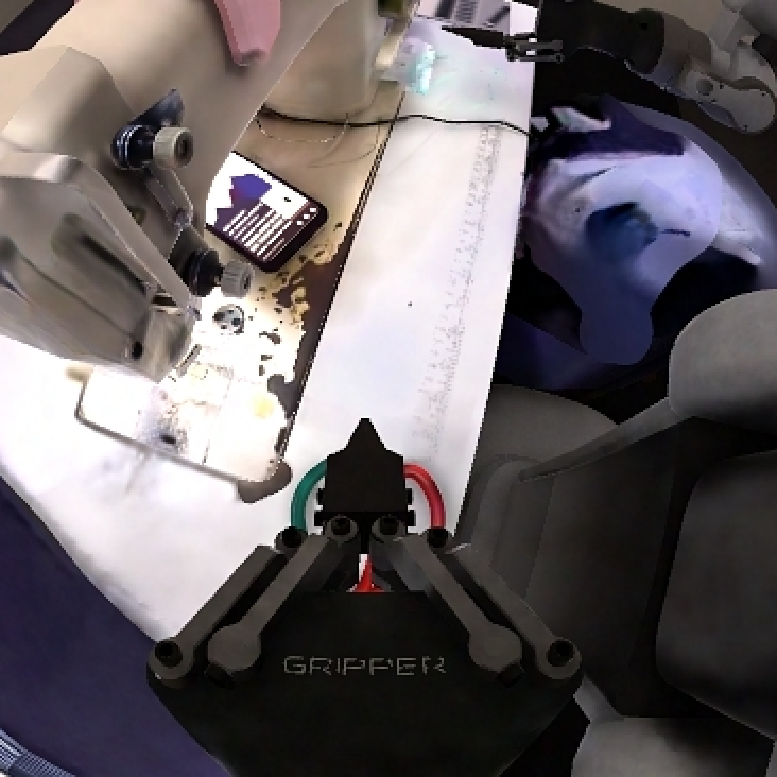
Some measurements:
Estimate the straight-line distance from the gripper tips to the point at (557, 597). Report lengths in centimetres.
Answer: 26.3 centimetres.
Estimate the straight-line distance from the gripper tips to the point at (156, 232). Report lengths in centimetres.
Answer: 12.0 centimetres.
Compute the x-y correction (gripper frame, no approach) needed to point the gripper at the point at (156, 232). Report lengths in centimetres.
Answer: Left by 9.0 centimetres / up by 7.2 centimetres.
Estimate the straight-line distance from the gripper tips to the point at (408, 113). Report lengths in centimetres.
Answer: 36.6 centimetres.
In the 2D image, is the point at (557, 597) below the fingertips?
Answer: Yes.
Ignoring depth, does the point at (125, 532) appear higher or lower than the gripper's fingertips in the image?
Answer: Lower.
